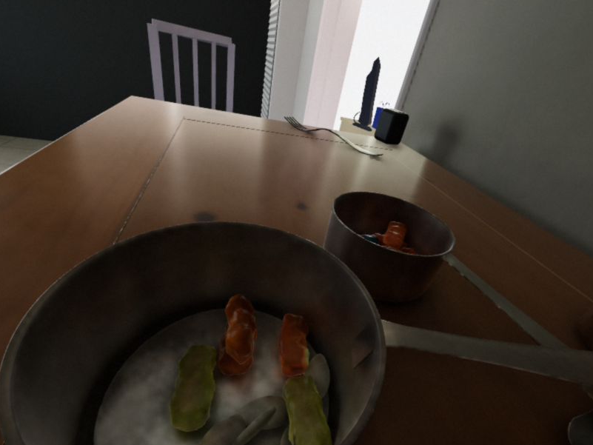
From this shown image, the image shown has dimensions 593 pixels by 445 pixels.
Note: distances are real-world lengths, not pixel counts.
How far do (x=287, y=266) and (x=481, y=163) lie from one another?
1.439ft

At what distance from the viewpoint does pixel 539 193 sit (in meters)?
0.330

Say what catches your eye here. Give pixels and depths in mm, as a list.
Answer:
- pumpkin seed (230, 428): 79 mm
- lime jelly sweet (199, 372): 88 mm
- orange jelly sweet (246, 329): 94 mm
- metal container (394, 283): 134 mm

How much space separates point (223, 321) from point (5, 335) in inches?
2.82

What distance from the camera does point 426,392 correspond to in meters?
0.101

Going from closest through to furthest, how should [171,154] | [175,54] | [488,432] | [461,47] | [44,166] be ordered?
1. [488,432]
2. [44,166]
3. [171,154]
4. [461,47]
5. [175,54]

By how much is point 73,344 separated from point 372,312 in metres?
0.082

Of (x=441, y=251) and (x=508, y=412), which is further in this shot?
(x=441, y=251)

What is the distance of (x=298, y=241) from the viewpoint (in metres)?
0.105

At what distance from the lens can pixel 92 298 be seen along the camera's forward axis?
8.2cm

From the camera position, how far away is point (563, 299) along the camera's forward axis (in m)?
0.172

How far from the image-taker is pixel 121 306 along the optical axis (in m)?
0.093

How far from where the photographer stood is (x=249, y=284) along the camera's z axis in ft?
0.400

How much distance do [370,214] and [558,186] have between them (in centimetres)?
29.1

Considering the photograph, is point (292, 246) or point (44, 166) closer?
point (292, 246)

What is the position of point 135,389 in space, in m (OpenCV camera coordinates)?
(-0.051, 0.055, 0.089)

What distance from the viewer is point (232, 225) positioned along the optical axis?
107 mm

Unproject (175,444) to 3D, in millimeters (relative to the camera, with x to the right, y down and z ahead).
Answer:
(-34, 65, 77)
